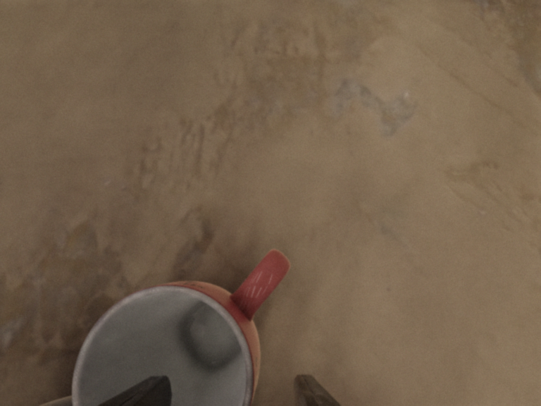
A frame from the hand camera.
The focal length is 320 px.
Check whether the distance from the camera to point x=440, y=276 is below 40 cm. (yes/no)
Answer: Yes
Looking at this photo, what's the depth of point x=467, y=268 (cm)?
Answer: 20.4 cm
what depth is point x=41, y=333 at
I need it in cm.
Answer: 21.5 cm
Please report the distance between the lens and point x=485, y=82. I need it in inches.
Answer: 8.9 in
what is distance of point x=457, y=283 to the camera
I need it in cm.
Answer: 20.3 cm
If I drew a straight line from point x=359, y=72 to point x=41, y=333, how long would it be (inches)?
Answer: 11.3 in
